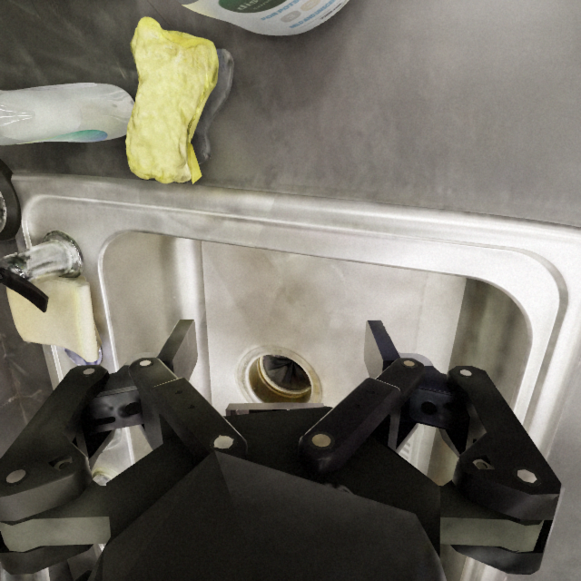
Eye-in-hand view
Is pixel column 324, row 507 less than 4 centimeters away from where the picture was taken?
No
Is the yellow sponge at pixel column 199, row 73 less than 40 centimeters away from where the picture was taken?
Yes
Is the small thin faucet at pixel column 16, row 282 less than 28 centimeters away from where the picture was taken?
No
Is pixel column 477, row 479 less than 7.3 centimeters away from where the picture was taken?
No
